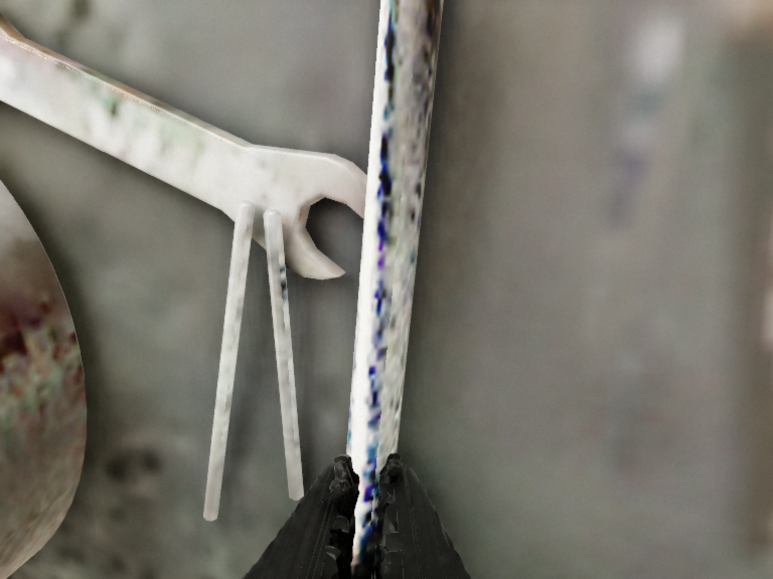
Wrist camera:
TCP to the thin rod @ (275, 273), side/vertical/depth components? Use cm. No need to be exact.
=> left: 1, up: 3, forward: 1
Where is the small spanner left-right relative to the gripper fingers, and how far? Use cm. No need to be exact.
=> left: 5
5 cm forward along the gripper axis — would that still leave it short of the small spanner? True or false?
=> false
